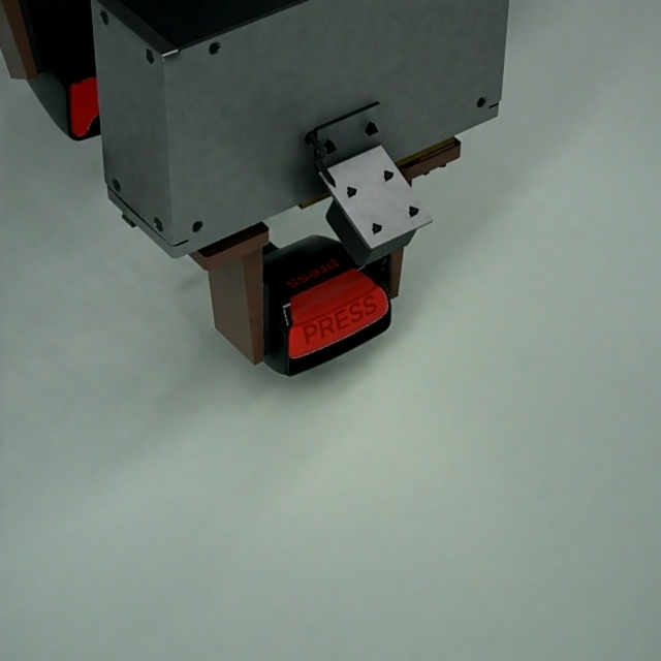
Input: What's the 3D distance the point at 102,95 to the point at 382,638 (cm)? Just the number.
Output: 20.8
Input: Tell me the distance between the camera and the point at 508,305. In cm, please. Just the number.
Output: 84.9
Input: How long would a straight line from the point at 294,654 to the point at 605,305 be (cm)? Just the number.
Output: 22.1
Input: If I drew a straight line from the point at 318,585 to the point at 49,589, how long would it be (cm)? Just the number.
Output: 9.4
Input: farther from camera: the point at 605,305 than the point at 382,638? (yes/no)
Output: yes
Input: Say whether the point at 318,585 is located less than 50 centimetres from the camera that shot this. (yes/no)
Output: no
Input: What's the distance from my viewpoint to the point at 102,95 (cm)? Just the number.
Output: 70.1
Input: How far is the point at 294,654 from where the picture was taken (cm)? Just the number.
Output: 71.3
